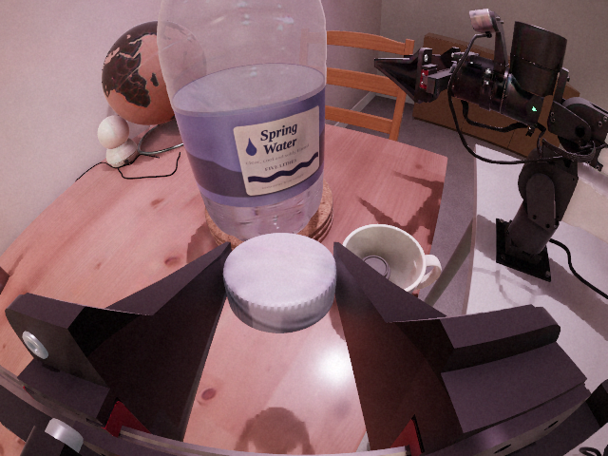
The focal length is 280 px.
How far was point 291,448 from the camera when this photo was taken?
195 mm

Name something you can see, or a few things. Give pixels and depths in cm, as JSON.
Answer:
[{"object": "chair", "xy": [365, 84], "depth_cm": 84.7}]

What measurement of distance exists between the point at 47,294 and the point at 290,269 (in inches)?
18.27

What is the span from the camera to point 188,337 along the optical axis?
0.241 ft

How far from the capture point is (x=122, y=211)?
422mm

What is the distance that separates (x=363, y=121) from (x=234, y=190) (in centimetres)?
81.5

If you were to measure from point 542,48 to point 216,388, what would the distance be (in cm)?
46.4

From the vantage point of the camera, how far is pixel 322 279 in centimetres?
9.3

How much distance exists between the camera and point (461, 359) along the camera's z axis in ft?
0.107

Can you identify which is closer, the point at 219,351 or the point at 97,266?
the point at 219,351

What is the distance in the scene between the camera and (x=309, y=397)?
231 mm

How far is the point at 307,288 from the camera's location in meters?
0.090

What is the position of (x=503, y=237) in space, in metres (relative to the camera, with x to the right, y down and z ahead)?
(0.283, 0.013, 0.324)

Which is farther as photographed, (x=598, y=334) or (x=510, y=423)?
(x=598, y=334)

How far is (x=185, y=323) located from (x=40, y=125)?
0.668m

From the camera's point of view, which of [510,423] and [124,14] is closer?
[510,423]

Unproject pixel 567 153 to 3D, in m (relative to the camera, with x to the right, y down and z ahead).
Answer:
(0.231, -0.065, 0.157)

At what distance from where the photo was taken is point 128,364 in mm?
47
